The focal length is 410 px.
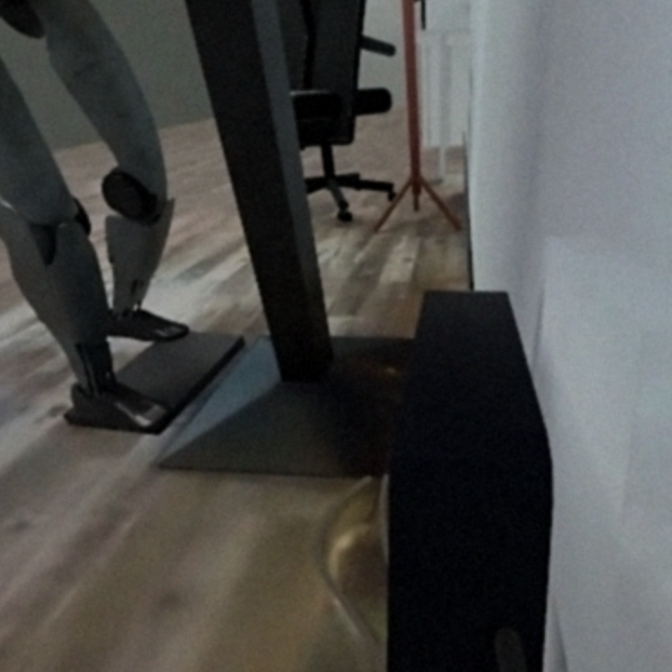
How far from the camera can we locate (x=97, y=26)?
0.74 m

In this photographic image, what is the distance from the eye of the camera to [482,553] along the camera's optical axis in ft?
0.18

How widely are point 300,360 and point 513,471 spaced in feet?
2.26

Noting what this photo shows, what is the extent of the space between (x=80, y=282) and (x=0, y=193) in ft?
0.44

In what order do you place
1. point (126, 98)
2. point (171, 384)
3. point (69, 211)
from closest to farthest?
point (69, 211), point (126, 98), point (171, 384)

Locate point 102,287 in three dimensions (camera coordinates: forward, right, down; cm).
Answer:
(71.3, -34.2, -7.6)

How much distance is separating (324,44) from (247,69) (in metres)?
1.35

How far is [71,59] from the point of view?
0.74 m

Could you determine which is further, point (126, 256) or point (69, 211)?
point (126, 256)

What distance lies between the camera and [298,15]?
157.4 cm

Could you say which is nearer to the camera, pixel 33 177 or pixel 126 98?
pixel 33 177

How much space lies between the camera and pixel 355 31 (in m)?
1.54

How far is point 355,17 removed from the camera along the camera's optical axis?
1519 mm

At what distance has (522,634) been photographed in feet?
0.18

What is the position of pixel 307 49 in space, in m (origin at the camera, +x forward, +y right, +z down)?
(1.609, -0.079, -1.094)

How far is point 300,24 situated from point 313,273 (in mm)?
1400

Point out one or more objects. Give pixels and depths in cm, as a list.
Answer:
- red coat stand (415, 177): 158.6 cm

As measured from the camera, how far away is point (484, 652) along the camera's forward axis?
0.182ft
